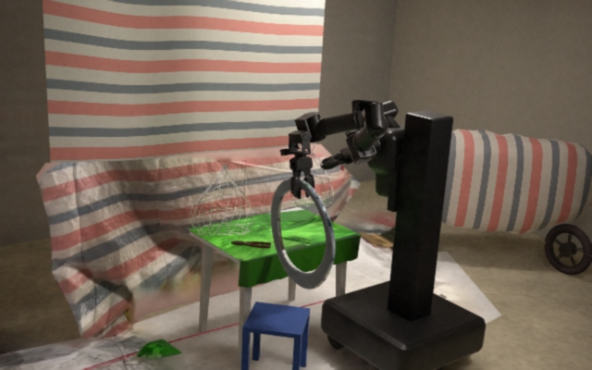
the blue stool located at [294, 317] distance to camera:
3.15 m.
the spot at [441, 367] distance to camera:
3.23 m.
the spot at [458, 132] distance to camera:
4.43 m.
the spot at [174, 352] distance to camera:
3.32 m.
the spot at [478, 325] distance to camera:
3.30 m.
